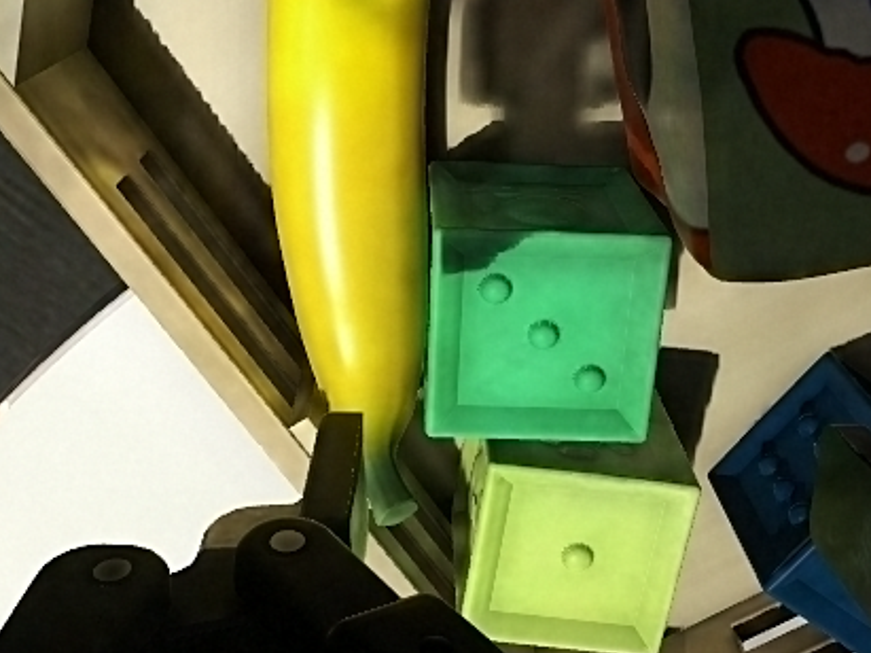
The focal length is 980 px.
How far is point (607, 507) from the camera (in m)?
0.247
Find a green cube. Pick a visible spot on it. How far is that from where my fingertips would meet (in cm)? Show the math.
Where the fingertips would meet: at (580, 446), depth ≈ 17.0 cm
Green cube: at (520, 304), depth ≈ 22.5 cm
Forward = object depth − fingertip depth = 22.5 − 17.0 = 5.5 cm
Right of the fingertips ≈ -0.6 cm
Down from the fingertips ≈ -2.1 cm
Distance = √(forward² + right² + down²) = √(5.5² + (-0.6)² + (-2.1)²) = 5.9 cm
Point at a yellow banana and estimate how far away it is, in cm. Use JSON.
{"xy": [354, 7], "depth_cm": 21.0}
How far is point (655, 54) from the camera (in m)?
0.193
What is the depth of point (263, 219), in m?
0.269
